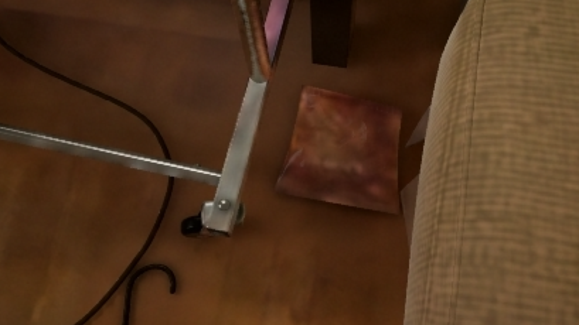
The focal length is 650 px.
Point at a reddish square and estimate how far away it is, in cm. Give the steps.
Location: (353, 166)
Endpoints: (291, 138), (397, 160)
Size in the image = √((397 − 291)² + (160 − 138)²) = 108 px
Physical size ≈ 13.2 cm
Distance = focal length × physical size ÷ size in the image = 650 × 13.2 ÷ 108 = 79.4 cm
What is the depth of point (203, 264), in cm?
77.5
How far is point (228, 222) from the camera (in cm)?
66.5
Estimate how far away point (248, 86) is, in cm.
71.7
